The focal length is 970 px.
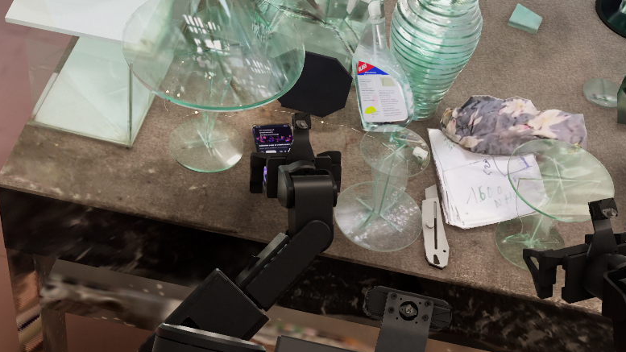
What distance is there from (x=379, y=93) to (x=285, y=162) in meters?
0.295

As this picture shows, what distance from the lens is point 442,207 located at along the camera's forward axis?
165.2 cm

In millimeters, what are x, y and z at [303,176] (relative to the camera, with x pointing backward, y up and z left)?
(-1433, 0, 14)

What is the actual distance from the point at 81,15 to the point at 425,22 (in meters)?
0.566

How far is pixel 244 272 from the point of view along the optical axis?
56.32 inches

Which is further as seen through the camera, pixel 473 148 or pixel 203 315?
pixel 473 148

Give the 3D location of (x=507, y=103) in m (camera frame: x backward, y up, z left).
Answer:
(-1.722, 0.129, -0.346)

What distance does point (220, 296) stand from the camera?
54.24 inches

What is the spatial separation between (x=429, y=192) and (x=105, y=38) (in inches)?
23.53

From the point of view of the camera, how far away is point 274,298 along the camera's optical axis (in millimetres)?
1393

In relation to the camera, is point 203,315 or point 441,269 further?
point 441,269

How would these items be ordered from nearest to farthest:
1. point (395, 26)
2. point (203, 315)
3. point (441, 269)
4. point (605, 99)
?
point (203, 315)
point (441, 269)
point (395, 26)
point (605, 99)

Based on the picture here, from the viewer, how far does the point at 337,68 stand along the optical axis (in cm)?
167.9

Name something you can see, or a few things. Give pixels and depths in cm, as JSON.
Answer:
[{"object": "clear green glass stand", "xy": [375, 217], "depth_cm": 161.3}]

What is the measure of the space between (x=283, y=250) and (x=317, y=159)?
0.183 m

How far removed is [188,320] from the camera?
1.394 m

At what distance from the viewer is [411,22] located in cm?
163.9

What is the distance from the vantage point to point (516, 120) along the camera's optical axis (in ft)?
5.548
